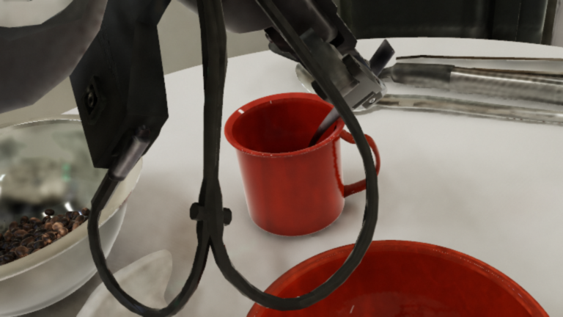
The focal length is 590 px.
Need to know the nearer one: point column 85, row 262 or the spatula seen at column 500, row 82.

point column 85, row 262

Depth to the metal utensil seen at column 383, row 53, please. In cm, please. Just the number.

39.7

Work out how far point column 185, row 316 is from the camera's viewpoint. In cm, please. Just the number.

39.8

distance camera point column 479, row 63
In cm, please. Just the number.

63.2

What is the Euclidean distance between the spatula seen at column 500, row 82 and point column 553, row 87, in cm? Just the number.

4.8

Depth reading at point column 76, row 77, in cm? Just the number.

27.8

